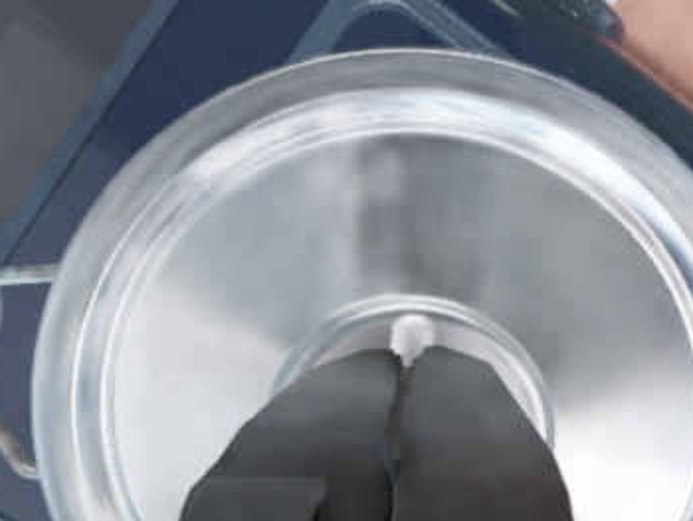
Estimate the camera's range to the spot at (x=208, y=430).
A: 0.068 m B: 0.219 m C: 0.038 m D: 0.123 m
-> D
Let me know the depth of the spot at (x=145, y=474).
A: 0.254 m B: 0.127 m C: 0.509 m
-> B
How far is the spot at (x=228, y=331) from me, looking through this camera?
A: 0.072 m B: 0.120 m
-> B
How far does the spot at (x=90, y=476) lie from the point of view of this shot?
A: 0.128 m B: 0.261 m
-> A
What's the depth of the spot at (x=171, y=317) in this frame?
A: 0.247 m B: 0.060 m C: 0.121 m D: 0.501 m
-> C
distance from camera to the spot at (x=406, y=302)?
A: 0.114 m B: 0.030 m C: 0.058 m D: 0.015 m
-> A
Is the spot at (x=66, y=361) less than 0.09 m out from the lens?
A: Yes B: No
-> B
